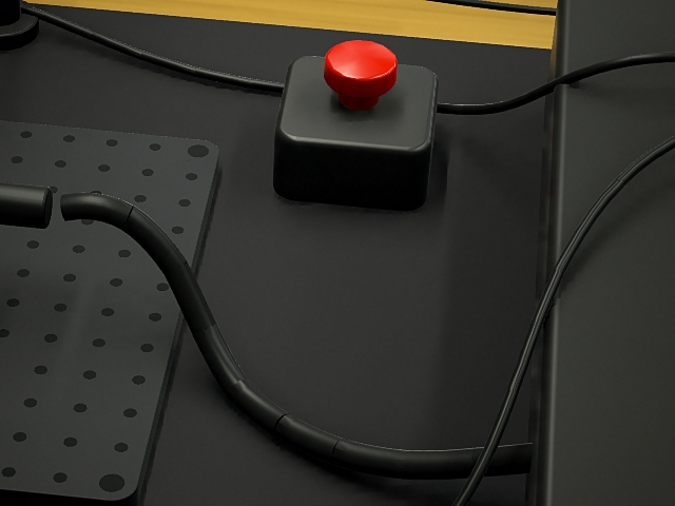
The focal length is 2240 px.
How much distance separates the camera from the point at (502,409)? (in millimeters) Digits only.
1054
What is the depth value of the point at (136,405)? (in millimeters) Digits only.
1130
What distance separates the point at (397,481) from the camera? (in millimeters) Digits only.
1114
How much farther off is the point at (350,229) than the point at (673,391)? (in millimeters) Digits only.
232
